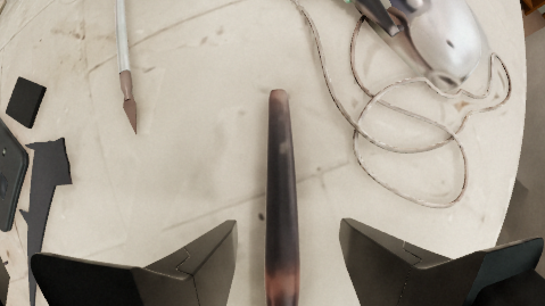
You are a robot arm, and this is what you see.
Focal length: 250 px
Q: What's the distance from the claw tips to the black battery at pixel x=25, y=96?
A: 218 mm
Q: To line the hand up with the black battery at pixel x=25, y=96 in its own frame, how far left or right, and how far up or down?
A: left by 198 mm, up by 79 mm
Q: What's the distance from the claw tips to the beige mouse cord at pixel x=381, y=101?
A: 87 mm
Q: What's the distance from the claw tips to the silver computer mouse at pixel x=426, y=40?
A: 126 mm
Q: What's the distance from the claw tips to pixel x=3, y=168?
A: 220 mm
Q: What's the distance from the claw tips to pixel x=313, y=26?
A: 113 mm
